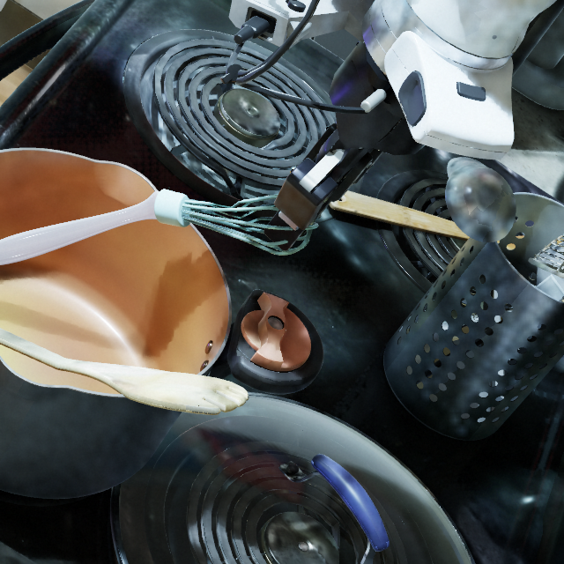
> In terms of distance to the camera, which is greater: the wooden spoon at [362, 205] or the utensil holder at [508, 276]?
wooden spoon
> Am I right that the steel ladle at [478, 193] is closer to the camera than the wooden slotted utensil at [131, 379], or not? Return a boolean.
false
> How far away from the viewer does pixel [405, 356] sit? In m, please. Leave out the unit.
1.53
